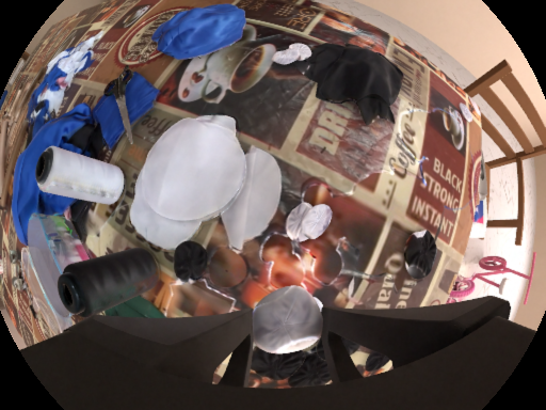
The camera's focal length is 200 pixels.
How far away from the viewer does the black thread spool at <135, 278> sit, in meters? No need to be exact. approx. 0.14 m
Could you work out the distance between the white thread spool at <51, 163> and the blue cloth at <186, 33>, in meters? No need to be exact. approx. 0.24 m
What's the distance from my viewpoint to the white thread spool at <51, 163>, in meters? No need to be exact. approx. 0.09 m
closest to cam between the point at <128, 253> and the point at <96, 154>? the point at <128, 253>
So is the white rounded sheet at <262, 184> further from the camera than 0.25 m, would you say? no
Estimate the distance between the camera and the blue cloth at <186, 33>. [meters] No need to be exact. approx. 0.19 m
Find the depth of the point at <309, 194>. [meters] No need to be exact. approx. 0.19 m
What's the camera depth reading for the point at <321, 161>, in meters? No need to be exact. approx. 0.19 m
